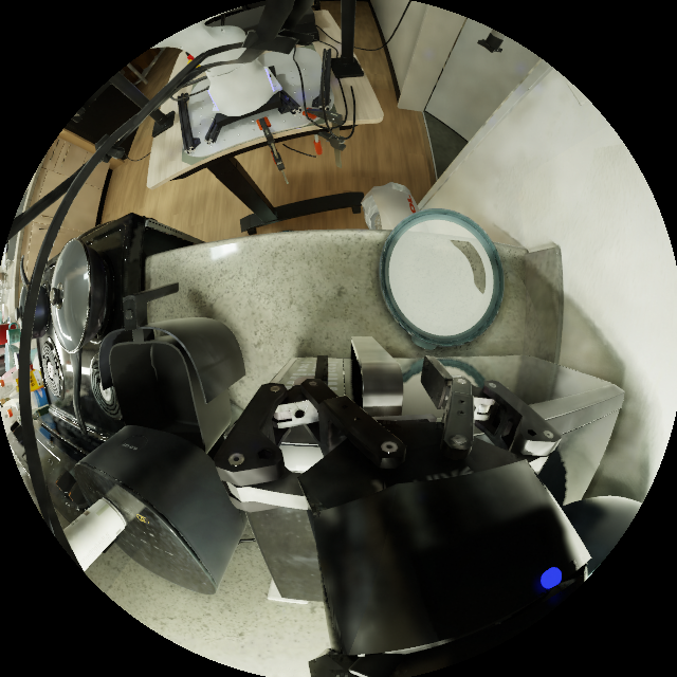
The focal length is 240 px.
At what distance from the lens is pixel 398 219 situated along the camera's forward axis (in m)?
0.913

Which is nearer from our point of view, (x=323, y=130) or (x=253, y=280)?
(x=253, y=280)

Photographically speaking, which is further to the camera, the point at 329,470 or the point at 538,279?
the point at 538,279

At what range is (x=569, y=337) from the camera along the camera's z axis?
29.3 centimetres

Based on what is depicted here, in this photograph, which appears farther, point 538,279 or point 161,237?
point 161,237

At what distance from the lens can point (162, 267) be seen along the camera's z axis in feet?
1.324

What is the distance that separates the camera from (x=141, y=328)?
26.3cm

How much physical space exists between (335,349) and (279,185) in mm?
1222

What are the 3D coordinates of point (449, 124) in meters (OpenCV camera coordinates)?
(0.756, -1.465, 1.034)

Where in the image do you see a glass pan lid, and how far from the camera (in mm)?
(71, 330), 281 mm

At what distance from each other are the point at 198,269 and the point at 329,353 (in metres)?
0.311

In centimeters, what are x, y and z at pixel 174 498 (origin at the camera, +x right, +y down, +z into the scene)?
(-19.7, 19.2, 19.1)

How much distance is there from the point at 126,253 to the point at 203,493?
48.1 cm

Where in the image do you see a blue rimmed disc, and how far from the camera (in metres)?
(432, 272), 0.401 metres

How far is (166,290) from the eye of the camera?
33.2cm

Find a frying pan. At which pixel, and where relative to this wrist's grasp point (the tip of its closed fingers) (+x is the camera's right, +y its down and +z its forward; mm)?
(99, 299), offset (-537, -102, 151)

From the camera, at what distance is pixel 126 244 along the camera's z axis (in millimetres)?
335

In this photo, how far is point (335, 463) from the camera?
0.236ft

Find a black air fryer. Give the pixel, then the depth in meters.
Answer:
[189,531], 0.180 meters

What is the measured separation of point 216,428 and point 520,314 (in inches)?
25.09

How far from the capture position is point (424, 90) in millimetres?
833
